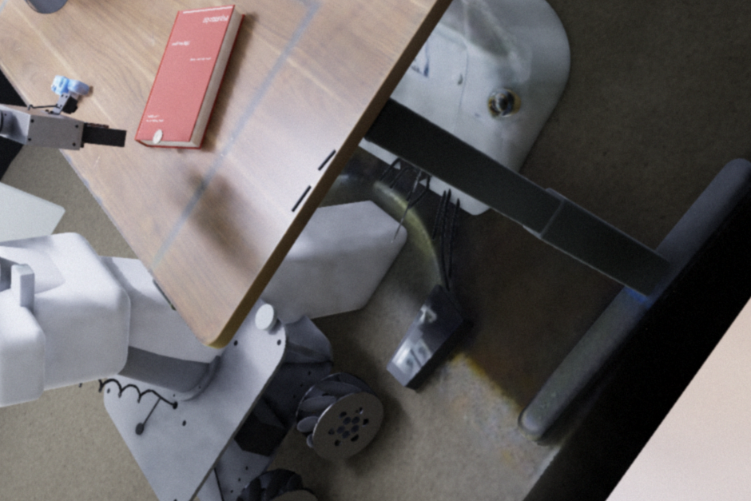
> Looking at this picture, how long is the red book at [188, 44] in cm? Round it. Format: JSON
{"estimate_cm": 24}
